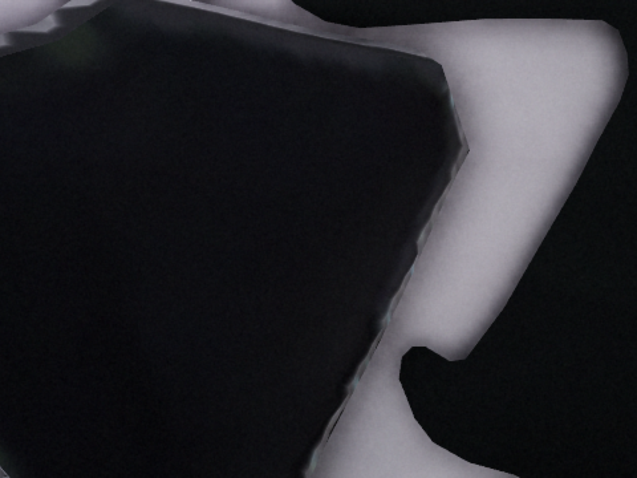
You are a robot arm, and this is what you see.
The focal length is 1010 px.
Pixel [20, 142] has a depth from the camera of eleven centimetres.
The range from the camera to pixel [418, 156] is eleven centimetres.
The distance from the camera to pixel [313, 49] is eleven centimetres.
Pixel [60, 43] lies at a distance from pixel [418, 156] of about four centimetres.
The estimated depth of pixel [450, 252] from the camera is twelve centimetres.
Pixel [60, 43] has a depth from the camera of eleven centimetres.
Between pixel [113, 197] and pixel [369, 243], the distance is three centimetres.
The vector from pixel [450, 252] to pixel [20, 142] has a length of five centimetres.
